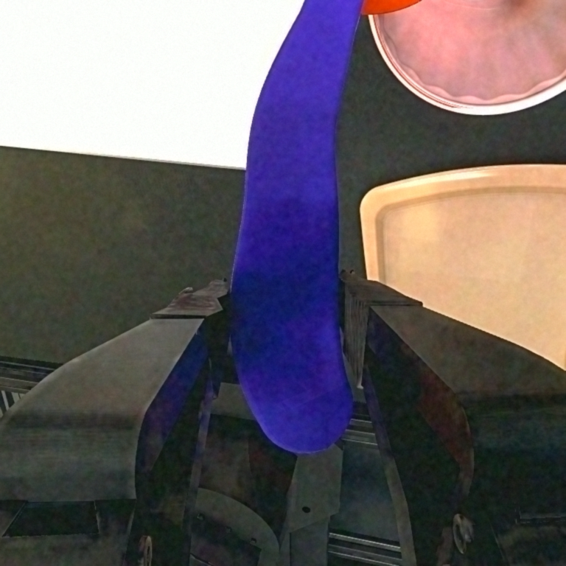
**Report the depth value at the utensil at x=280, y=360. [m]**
I'd say 0.132 m.

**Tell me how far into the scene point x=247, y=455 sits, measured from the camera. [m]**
The depth is 0.439 m.

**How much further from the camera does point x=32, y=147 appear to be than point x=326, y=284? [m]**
That's about 0.269 m.

